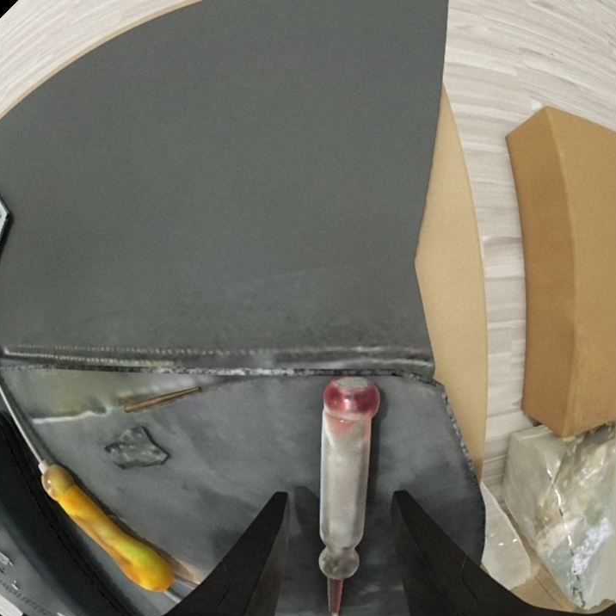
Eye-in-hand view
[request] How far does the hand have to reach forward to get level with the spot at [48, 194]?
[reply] 2.9 cm
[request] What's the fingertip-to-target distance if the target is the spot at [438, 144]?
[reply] 12.4 cm
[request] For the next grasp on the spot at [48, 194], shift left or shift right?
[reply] Left
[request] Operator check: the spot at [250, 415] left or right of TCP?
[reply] Left
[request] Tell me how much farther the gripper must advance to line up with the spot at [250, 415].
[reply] 1.3 cm
